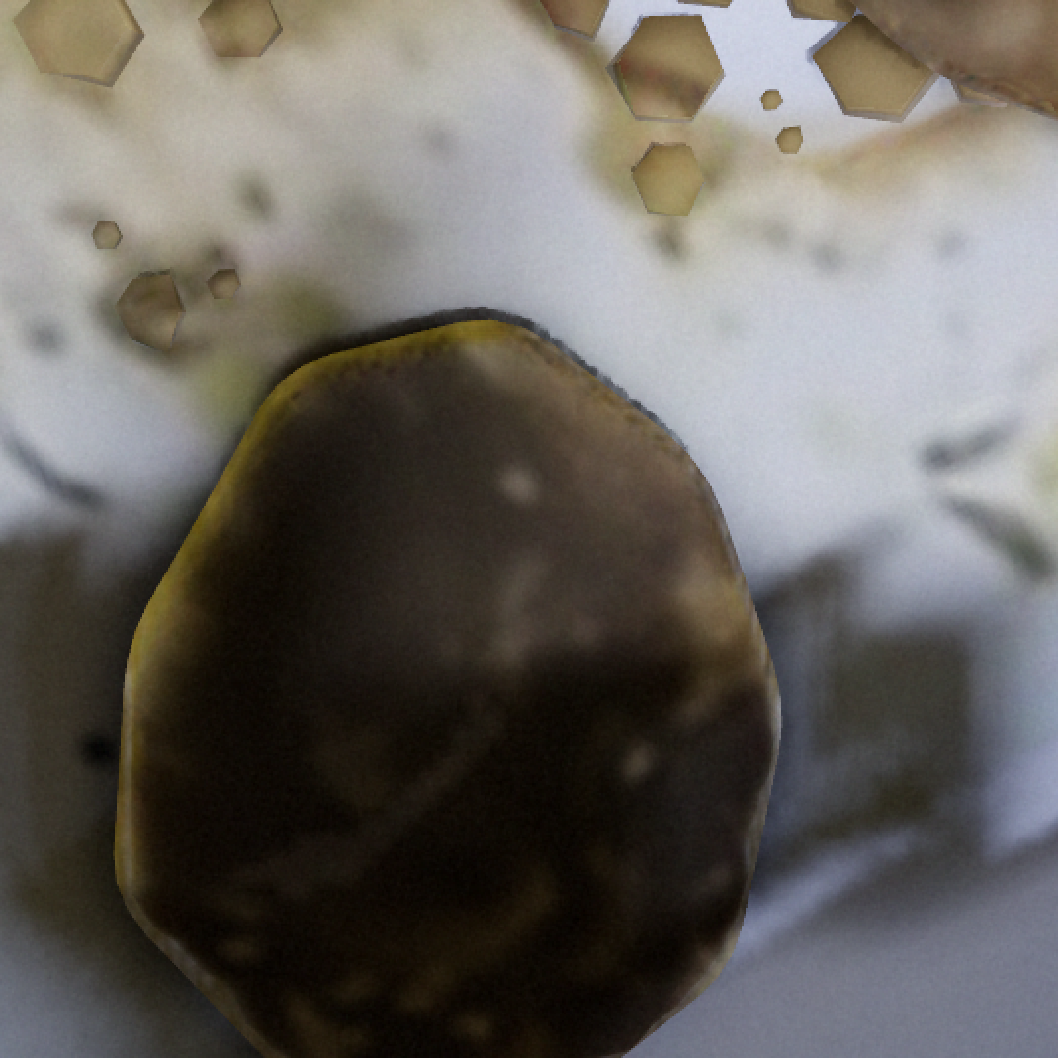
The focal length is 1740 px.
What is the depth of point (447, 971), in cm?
19.8
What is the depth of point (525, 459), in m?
0.191
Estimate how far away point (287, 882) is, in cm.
19.6
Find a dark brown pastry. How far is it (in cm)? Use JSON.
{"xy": [477, 716], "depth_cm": 19.3}
